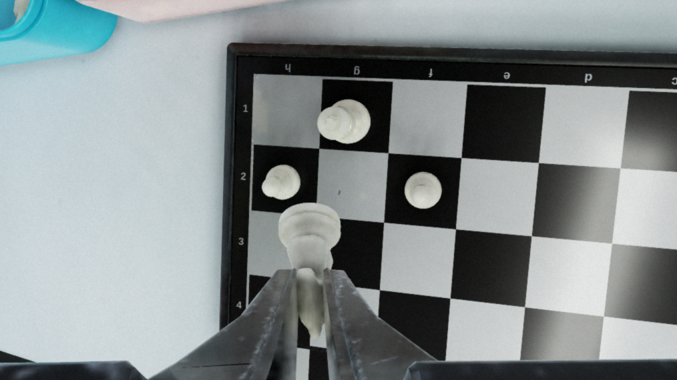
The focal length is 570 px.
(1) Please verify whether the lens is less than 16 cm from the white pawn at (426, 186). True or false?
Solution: False
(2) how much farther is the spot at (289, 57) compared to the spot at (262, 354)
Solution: Around 17 cm deeper.
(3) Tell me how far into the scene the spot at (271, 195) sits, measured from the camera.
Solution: 24 cm.
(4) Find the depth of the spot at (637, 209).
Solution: Roughly 24 cm from the viewpoint.
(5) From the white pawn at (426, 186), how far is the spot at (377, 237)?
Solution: Around 4 cm.
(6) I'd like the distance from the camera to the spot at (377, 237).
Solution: Depth: 26 cm.
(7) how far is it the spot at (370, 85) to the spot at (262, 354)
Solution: Roughly 18 cm.
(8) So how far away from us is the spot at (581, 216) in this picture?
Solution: It's 24 cm away.
